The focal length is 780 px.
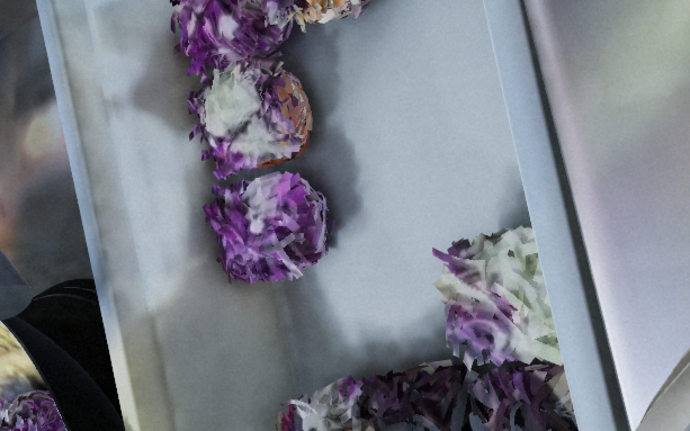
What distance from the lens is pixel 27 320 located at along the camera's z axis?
66.1 cm

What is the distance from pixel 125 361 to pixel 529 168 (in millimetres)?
269

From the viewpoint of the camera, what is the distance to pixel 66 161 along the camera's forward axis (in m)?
0.65

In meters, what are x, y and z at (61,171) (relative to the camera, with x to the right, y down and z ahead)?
(-0.234, -0.036, 0.654)

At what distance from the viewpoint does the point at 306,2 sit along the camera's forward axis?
420mm

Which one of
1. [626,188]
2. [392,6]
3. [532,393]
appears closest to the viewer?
[626,188]

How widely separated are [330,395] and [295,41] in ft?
0.70

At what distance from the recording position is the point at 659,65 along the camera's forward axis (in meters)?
0.23

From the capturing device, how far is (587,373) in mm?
268

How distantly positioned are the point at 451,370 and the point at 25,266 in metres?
0.46

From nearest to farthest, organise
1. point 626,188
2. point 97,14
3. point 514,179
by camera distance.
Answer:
1. point 626,188
2. point 514,179
3. point 97,14

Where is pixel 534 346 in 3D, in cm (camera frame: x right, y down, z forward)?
(8.6, 5.9, 35.1)

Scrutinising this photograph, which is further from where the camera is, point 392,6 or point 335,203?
point 335,203

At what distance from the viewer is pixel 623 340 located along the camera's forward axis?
0.819 ft

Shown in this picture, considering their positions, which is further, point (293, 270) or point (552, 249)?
point (293, 270)

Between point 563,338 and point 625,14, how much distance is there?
0.11m

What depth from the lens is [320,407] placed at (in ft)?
1.44

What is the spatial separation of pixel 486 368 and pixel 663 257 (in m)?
0.20

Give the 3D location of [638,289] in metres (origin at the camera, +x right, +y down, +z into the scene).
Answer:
(0.094, 0.024, 0.245)

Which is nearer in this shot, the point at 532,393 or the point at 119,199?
the point at 532,393

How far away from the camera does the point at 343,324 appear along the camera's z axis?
1.575 ft

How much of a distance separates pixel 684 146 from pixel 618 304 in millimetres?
54

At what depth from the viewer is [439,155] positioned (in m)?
0.43
